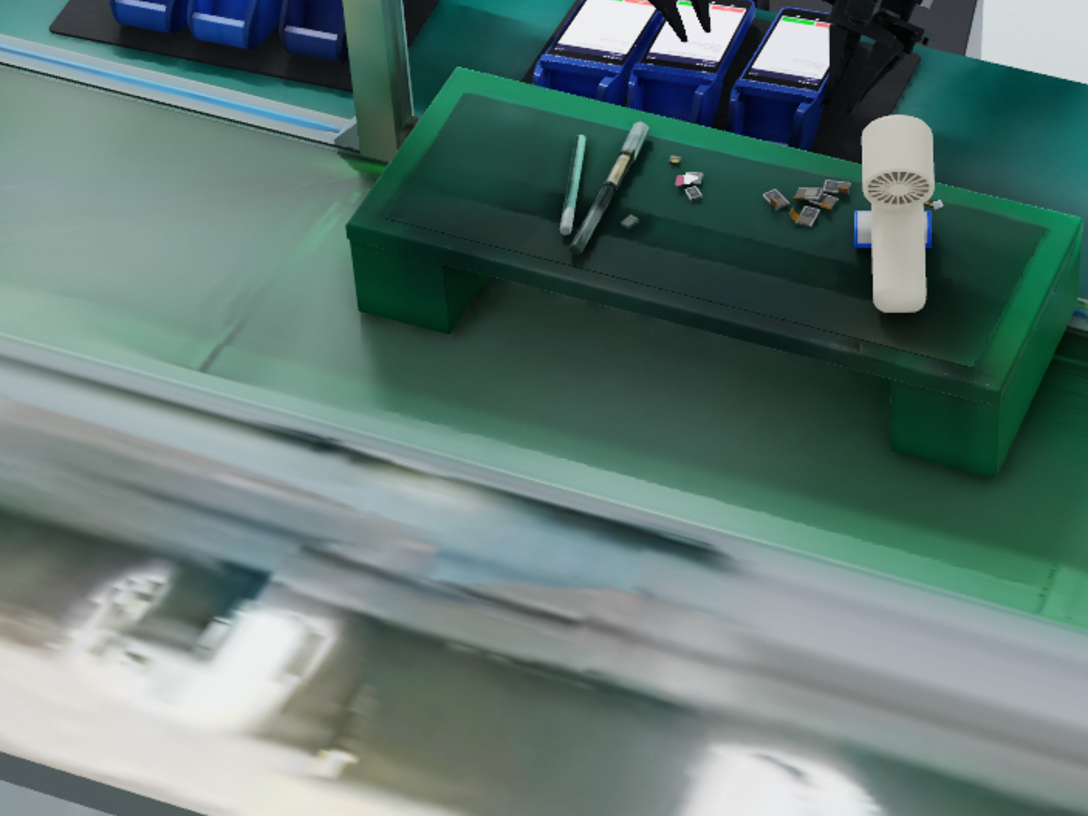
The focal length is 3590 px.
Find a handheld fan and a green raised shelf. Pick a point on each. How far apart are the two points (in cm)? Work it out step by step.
Handheld fan: at (901, 144), depth ≈ 304.9 cm
Green raised shelf: at (952, 394), depth ≈ 301.5 cm
Difference in the image plane ≈ 21.5 cm
Depth difference = 304.9 - 301.5 = 3.4 cm
Total distance = √(difference in the image plane² + depth difference²) = √(21.5² + 3.4²) = 21.8 cm
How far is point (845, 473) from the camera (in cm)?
307.3
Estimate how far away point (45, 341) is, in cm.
320.8
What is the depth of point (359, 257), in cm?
318.3
